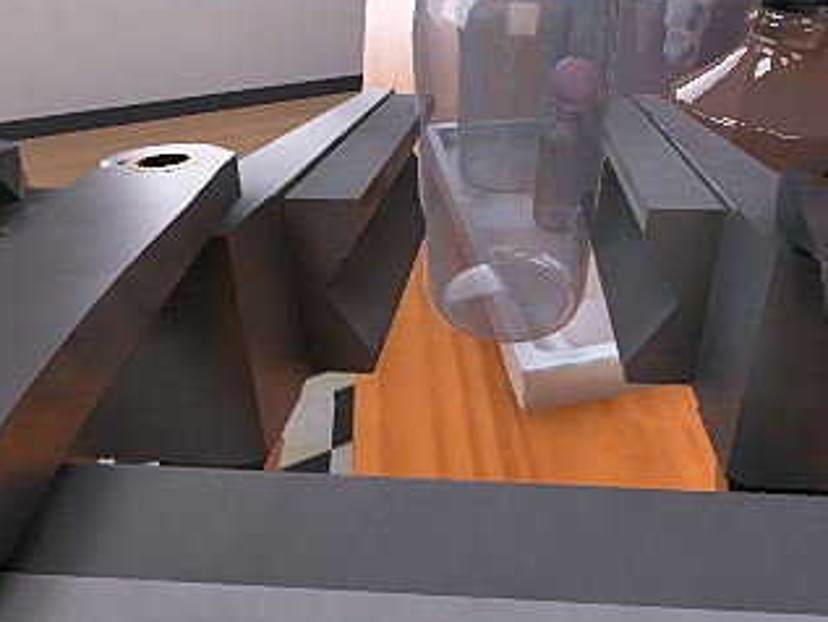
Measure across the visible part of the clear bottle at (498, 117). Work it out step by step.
Physical size ≈ 2.9 cm
Edges: (420, 117), (607, 117)
Size in the image = 607 − 420 = 187 px
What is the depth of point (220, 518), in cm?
2.3
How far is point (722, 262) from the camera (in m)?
0.06
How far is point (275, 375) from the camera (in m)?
0.06
